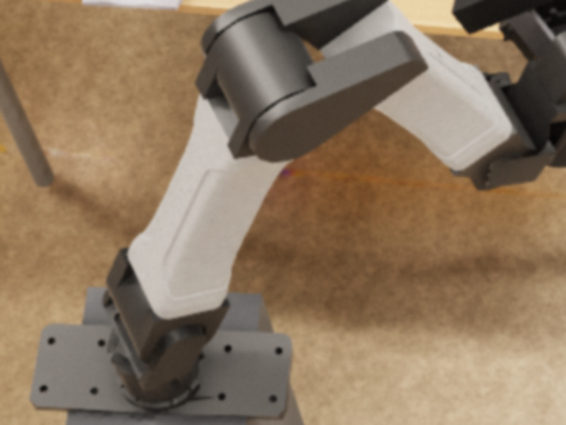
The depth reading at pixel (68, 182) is 243 cm.
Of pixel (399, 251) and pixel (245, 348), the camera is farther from pixel (399, 251).
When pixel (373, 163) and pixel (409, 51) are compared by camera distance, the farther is pixel (373, 163).
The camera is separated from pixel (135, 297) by 171 cm.
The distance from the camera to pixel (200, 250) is 164 cm.
